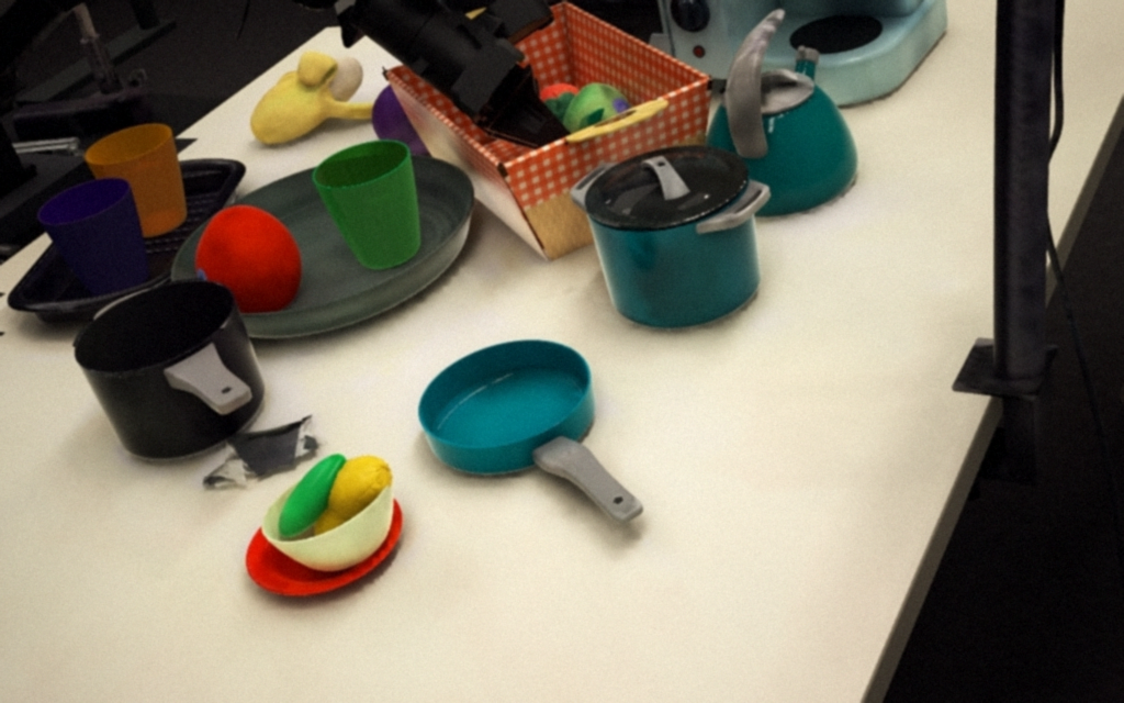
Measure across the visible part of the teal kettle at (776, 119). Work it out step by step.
Actual span ≈ 13.0 cm
Edges: (733, 57), (831, 199)
Span in the image = sqrt((831 - 733)^2 + (199 - 57)^2) = 173 px
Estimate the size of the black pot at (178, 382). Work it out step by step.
Actual span ≈ 10.8 cm
Edges: (96, 397), (251, 344)
Span in the image = sqrt((251 - 96)^2 + (397 - 344)^2) = 164 px
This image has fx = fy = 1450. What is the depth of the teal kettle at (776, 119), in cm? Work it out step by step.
Distance from the camera = focal length * actual span / span in the image = 1450 * 13.0 / 173 = 109.0 cm
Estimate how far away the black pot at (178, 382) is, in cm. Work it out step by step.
Distance from the camera = focal length * actual span / span in the image = 1450 * 10.8 / 164 = 95.5 cm
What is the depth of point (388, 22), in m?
1.129
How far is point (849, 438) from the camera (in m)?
0.851
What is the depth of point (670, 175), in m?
0.962
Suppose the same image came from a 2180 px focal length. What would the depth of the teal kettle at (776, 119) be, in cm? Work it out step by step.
Distance from the camera = focal length * actual span / span in the image = 2180 * 13.0 / 173 = 163.8 cm
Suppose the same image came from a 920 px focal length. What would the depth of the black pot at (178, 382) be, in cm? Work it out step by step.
Distance from the camera = focal length * actual span / span in the image = 920 * 10.8 / 164 = 60.6 cm
